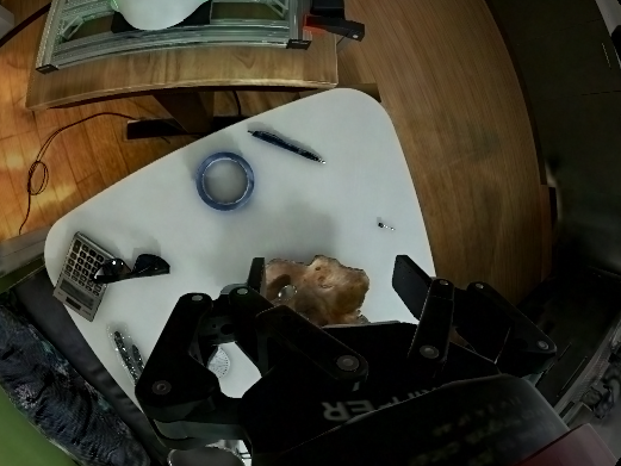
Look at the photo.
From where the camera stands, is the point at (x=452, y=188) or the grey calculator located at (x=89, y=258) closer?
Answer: the grey calculator located at (x=89, y=258)
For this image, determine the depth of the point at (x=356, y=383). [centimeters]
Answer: 6.4 cm
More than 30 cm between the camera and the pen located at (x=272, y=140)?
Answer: yes
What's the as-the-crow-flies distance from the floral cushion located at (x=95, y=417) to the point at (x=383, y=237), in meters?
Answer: 1.044 m
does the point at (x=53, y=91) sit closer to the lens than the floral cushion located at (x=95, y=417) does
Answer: yes
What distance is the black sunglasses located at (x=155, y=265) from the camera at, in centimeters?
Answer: 43.1 cm
